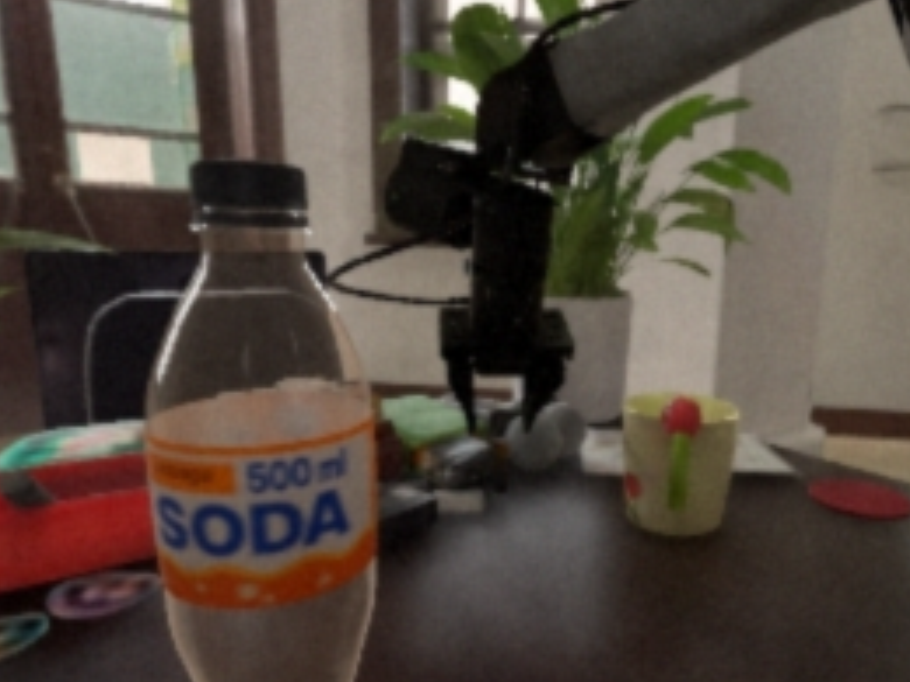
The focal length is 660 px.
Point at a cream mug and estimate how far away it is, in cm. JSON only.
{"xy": [680, 484], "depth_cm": 45.1}
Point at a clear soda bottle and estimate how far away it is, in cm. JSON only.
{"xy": [236, 442], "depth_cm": 16.4}
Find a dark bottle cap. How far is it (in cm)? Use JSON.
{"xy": [285, 190], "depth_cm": 17.2}
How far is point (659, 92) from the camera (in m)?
0.406
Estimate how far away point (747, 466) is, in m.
0.651
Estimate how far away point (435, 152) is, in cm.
48.1
